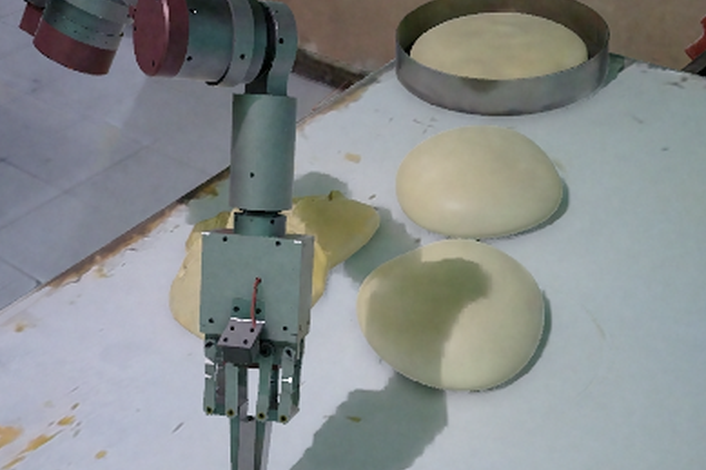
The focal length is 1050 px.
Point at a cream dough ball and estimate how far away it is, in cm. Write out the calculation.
Location: (503, 175)
Edge pixels: (396, 182), (560, 182)
Span in the image = 560 - 396 = 164 px
Actual span: about 19.9 cm
Depth = focal length * actual span / span in the image = 1050 * 19.9 / 164 = 127.4 cm
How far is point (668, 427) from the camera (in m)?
0.993
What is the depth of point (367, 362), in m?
1.086
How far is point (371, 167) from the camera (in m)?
1.383
